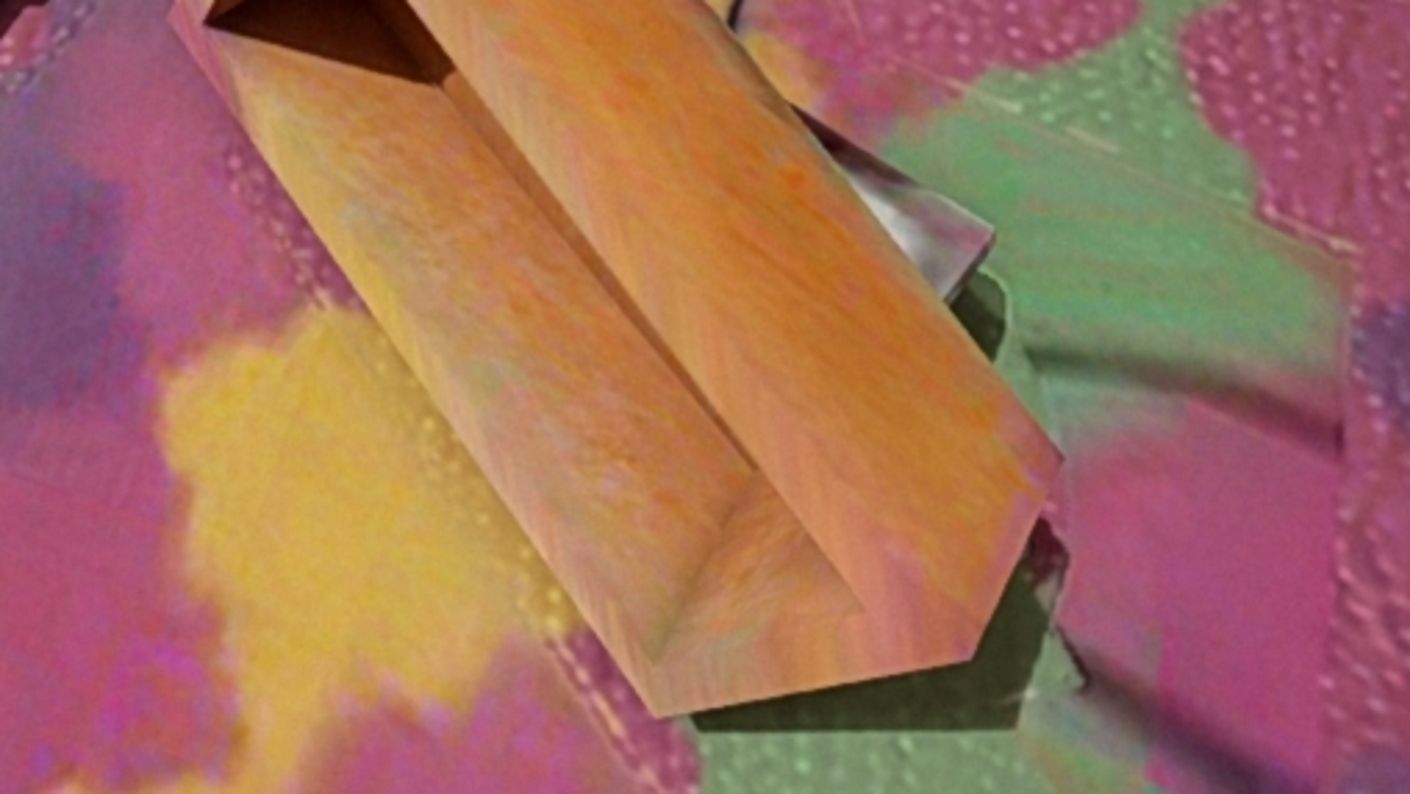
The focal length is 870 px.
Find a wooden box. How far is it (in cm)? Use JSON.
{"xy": [778, 473], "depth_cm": 12.3}
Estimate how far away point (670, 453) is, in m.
0.177
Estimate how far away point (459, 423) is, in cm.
17.1
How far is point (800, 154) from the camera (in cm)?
14.7
